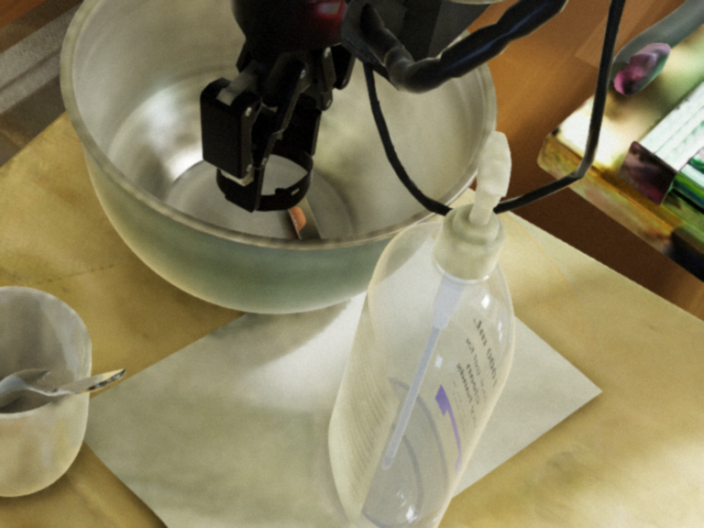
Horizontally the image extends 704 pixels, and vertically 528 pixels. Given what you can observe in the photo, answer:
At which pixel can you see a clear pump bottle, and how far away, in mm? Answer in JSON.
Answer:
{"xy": [409, 448], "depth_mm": 710}

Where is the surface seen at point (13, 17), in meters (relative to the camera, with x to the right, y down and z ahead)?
(-0.556, -0.404, 2.307)

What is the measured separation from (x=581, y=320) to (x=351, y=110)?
0.210 meters

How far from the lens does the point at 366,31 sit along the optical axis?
2.267 ft

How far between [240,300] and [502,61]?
1.700m

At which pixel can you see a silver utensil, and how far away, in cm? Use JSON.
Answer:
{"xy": [23, 379], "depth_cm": 74.6}

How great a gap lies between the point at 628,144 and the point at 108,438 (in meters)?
0.529

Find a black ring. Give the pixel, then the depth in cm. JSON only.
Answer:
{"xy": [273, 200], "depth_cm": 84.4}

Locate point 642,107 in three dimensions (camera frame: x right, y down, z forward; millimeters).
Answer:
(241, -130, 1167)

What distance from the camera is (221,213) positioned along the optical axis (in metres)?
0.927

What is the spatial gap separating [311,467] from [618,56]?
49.9cm

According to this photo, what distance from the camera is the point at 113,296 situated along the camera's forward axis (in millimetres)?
875

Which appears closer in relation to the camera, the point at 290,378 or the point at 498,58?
the point at 290,378

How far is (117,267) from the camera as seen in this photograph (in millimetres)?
889

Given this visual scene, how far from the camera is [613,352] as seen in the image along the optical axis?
914 mm

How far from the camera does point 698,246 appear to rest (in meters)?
1.084

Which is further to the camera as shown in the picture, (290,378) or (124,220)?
(290,378)

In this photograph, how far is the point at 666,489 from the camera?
0.856m

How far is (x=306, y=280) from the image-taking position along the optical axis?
78.9 cm

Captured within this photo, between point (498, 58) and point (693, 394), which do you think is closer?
point (693, 394)
